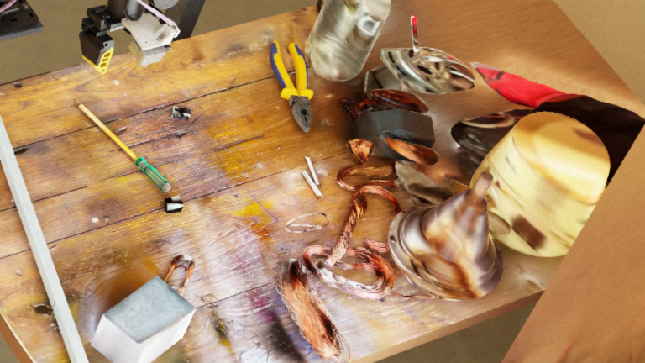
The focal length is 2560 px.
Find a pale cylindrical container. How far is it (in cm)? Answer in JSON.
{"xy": [337, 31], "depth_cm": 437.5}
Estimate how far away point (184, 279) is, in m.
4.013
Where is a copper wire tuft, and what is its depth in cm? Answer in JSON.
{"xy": [293, 272], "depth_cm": 407.0}
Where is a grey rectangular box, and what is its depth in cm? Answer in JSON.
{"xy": [158, 327], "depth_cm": 384.2}
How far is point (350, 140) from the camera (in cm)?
433.3
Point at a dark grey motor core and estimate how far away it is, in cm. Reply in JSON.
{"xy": [400, 128], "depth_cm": 432.8}
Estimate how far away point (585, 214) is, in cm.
427.5
